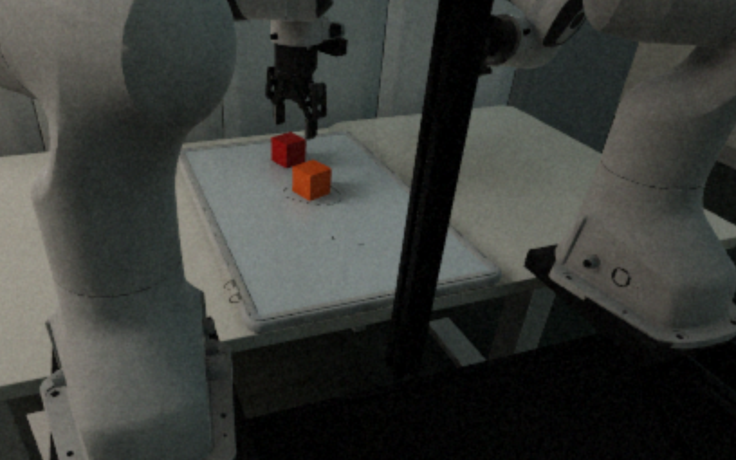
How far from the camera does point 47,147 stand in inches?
46.40

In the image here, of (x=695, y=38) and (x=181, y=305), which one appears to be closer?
(x=181, y=305)

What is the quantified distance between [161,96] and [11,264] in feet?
2.13

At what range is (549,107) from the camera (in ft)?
5.65

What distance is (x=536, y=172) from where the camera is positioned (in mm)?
1228

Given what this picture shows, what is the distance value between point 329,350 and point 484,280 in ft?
3.20

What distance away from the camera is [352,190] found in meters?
1.06

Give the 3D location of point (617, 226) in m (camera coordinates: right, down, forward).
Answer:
(0.281, -0.001, 0.694)

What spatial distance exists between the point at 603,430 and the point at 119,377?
0.49 metres

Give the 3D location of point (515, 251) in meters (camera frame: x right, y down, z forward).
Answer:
(0.231, 0.038, 0.953)

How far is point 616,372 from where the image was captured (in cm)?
69.3

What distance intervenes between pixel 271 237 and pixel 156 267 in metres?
0.46

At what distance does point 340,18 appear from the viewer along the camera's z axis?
1.32 meters

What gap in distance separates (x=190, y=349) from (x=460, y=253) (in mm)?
533

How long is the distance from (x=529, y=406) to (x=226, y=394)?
1.076ft

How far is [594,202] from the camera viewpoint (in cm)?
72.0

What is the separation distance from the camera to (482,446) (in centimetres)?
57.7

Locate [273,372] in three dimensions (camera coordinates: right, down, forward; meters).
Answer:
(-0.284, 0.423, 1.629)

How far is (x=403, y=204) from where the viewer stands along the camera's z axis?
1.03 metres
